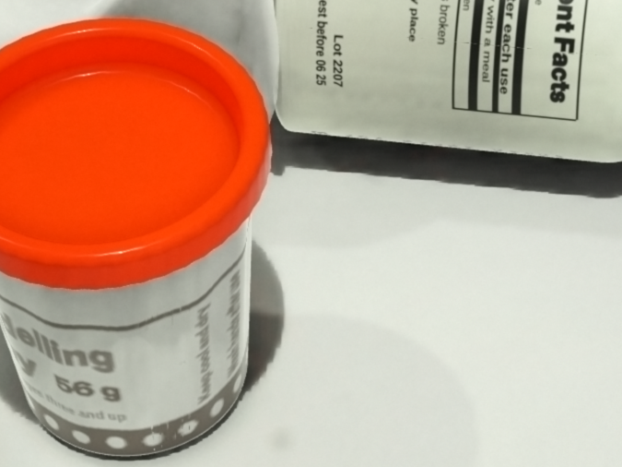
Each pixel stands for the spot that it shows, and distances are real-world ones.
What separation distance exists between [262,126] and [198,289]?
0.086 ft

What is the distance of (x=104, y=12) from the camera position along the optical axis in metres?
0.405

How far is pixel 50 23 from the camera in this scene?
417 millimetres

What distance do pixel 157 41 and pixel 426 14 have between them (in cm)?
5.1

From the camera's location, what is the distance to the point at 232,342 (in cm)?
39.0

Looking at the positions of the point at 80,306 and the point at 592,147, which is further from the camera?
the point at 592,147

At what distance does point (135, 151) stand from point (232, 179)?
21 mm

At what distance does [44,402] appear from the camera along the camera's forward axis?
0.393m

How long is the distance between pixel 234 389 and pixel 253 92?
54mm

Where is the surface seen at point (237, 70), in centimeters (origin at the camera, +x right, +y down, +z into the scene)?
(-1.1, -2.5, 37.6)

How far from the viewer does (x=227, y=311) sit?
0.383 m

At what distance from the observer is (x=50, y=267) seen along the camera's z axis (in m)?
0.354

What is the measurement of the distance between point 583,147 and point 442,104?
1.00 inches

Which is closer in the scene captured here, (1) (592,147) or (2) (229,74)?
(2) (229,74)

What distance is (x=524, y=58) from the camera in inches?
16.06

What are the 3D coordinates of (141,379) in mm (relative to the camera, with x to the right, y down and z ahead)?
(-26, 23, 380)

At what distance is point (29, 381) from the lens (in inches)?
15.40

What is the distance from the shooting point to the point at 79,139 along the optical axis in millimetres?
378

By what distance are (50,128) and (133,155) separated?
1.5 centimetres

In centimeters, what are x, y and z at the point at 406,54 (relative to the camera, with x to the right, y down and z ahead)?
(1.6, -3.0, 41.1)
